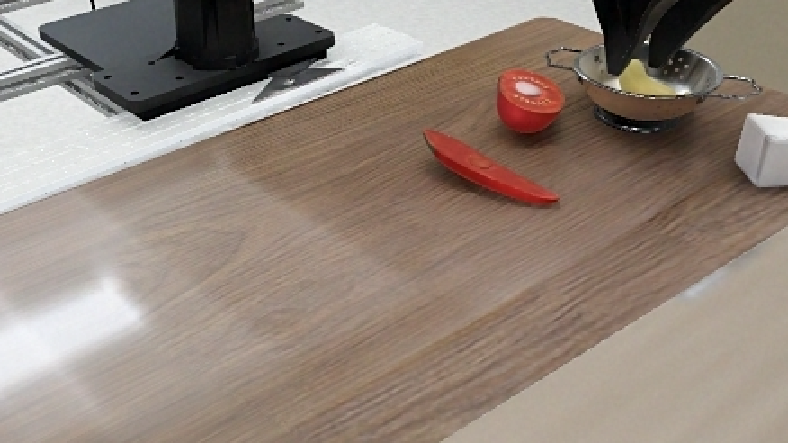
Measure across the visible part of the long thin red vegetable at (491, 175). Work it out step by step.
Actual size ≈ 8.7 cm
Edges: (424, 138), (541, 203)
Size in the image = √((541 - 424)² + (203 - 138)²) = 134 px
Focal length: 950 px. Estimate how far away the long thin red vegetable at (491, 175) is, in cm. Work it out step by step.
Distance = focal length · actual size / size in the image = 950 · 8.7 / 134 = 61.7 cm
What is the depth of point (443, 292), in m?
0.520
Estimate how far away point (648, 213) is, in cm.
57.9
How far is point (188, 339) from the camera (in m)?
0.495
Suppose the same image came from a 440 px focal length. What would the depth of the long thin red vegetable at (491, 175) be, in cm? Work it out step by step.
Distance = focal length · actual size / size in the image = 440 · 8.7 / 134 = 28.6 cm
